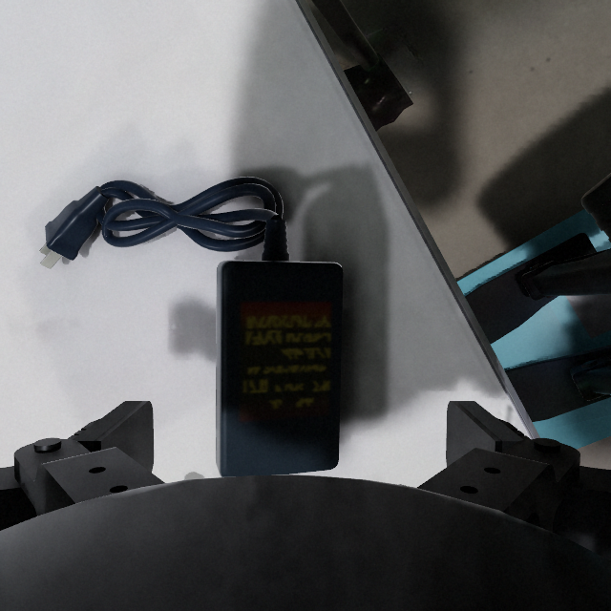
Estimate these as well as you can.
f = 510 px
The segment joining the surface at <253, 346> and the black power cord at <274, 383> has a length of 0.018 m.
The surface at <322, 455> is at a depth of 0.214 m.
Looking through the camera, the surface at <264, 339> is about 0.203 m away.
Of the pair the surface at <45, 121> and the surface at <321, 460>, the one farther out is the surface at <45, 121>.
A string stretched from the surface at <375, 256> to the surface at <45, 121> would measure 0.216 m.
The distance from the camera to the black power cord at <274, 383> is 0.205 m.
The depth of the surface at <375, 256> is 0.223 m.
